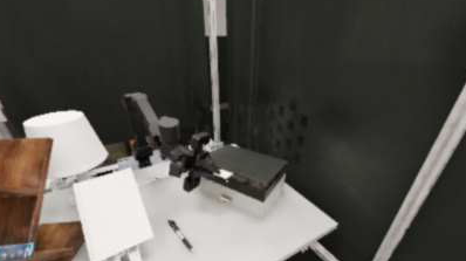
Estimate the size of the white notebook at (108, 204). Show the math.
Actual span ≈ 18.7 cm
Endpoints: (101, 177), (122, 251)
Apparent span = √((122 - 101)² + (251 - 177)²) = 77 px
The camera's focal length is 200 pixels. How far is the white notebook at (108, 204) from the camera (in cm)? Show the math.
Distance from the camera = focal length × actual span / apparent span = 200 × 18.7 / 77 = 48.6 cm
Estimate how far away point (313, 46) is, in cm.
60.9
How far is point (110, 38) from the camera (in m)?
1.30
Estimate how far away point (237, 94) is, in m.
1.39
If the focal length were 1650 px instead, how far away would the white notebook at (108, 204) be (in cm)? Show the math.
Distance from the camera = focal length × actual span / apparent span = 1650 × 18.7 / 77 = 400.7 cm
